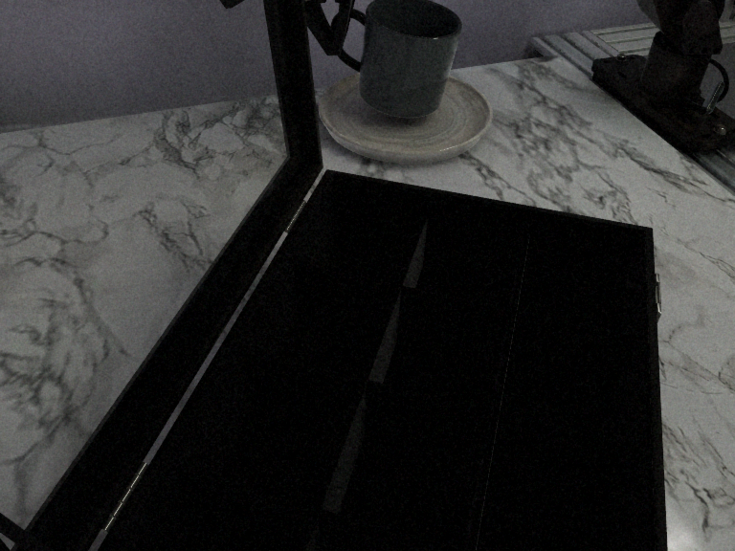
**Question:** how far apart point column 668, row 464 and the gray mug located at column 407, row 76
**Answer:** 42 cm

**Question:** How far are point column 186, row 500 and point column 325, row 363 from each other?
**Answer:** 14 cm

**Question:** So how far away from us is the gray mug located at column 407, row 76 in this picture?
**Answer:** 65 cm

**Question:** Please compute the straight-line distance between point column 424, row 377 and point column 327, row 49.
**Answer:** 38 cm

